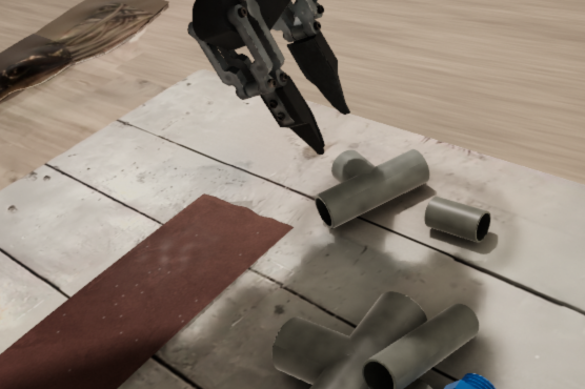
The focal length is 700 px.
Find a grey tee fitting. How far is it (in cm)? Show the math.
Location: (345, 205)
Edges: (314, 202), (417, 150)
Apparent size = √((417 - 314)² + (202 - 150)²) = 115 px
Real size ≈ 8.3 cm
Depth = focal length · real size / apparent size = 700 · 8.3 / 115 = 50.5 cm
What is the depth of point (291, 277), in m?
0.47
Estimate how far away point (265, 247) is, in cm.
49.4
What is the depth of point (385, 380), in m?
0.36
